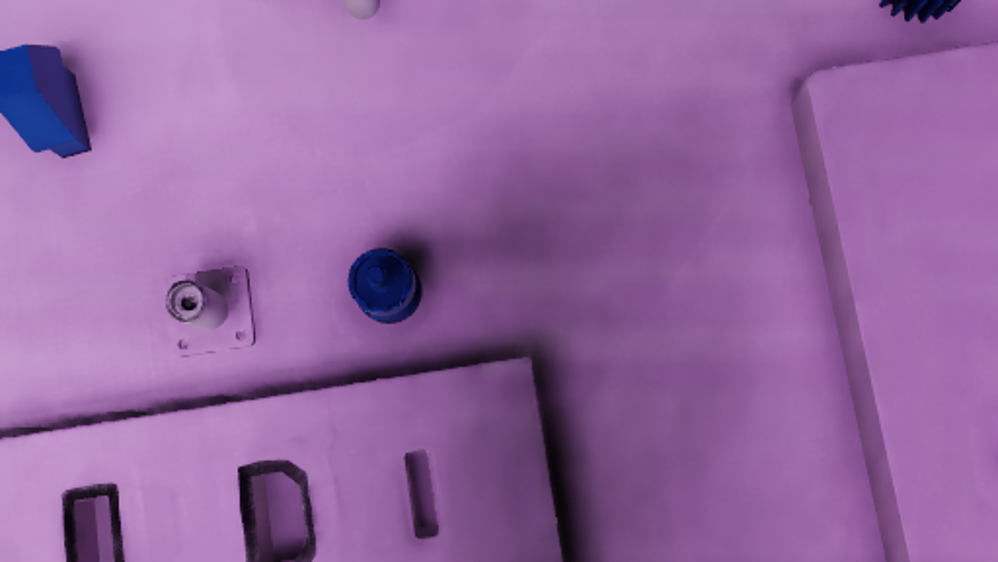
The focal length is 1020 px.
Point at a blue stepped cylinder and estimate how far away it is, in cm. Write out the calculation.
Pixel: (379, 281)
Endpoints: (360, 309), (407, 263)
Size in pixels = √((407 - 360)² + (309 - 263)²) = 66 px
True size ≈ 1.3 cm
Depth = focal length × true size / size in pixels = 1020 × 1.3 / 66 = 20.1 cm
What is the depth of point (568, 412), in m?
0.213
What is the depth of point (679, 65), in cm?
22.4
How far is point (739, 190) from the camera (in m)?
0.219
